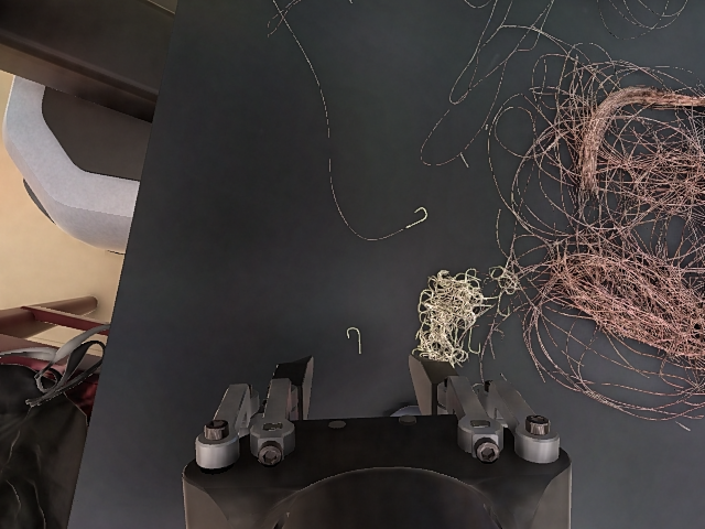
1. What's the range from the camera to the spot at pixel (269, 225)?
11.1in from the camera.
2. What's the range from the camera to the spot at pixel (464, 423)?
4.8in from the camera.
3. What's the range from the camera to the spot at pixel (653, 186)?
11.3in from the camera.
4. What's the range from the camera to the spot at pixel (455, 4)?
11.7in from the camera.
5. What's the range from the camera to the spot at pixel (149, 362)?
10.8in from the camera.
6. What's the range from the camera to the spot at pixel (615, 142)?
11.0in from the camera.
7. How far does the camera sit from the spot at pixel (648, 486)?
It's about 10.9in away.
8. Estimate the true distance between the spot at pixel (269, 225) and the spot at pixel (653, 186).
Around 9.0in.
